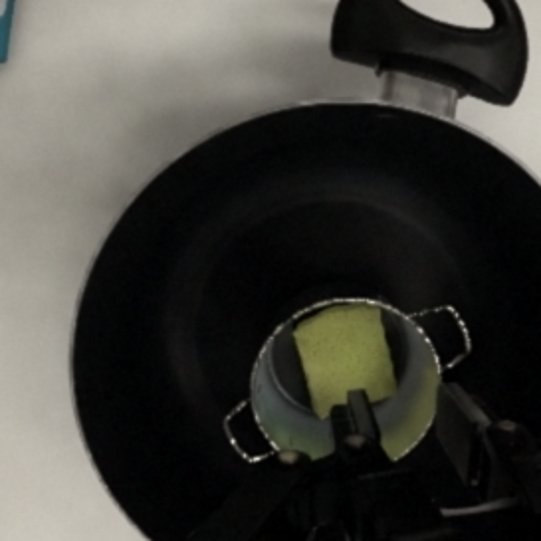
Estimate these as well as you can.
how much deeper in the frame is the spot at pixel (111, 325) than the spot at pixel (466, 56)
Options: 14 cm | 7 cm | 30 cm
7 cm
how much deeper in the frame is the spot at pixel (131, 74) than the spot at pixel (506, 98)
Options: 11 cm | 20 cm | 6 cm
11 cm
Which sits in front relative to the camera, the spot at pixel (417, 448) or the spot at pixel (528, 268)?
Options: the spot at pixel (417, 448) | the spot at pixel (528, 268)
the spot at pixel (528, 268)
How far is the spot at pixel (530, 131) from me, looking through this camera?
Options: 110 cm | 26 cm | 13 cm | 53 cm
26 cm
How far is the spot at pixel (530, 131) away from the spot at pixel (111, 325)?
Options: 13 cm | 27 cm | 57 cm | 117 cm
27 cm
